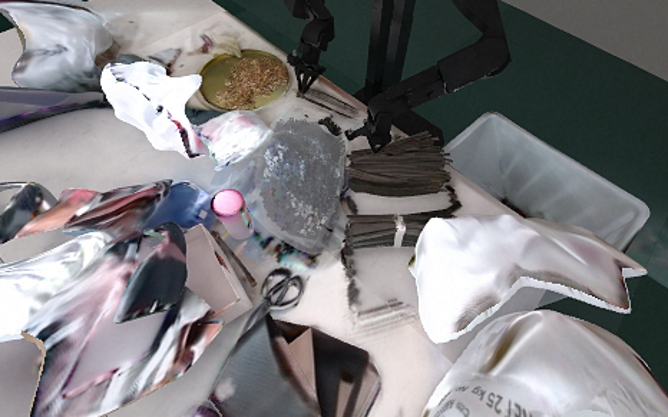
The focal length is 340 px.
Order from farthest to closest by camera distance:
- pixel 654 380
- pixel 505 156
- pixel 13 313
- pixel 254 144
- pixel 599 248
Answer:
pixel 505 156 > pixel 254 144 > pixel 599 248 > pixel 13 313 > pixel 654 380

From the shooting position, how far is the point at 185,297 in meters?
0.796

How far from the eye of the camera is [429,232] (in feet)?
2.680

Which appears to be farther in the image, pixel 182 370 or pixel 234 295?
pixel 234 295

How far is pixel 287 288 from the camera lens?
90.6cm

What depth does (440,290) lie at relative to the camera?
29.46 inches

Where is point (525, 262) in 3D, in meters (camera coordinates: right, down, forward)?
(0.457, 0.130, 0.760)

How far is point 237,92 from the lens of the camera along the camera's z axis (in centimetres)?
126.3

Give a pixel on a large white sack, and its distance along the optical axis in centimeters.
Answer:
(501,248), 79.2 centimeters

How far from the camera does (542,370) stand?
0.588 meters

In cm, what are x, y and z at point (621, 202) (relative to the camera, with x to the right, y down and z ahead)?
(101.6, -2.0, 109.7)

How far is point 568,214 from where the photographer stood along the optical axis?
1.280m

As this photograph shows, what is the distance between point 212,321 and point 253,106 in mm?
780

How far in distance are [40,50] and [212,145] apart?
66.7 centimetres

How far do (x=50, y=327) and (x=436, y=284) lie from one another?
0.794 meters

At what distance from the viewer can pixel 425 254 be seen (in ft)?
2.663

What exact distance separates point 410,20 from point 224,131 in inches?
31.41

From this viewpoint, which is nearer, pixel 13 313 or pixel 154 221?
pixel 13 313
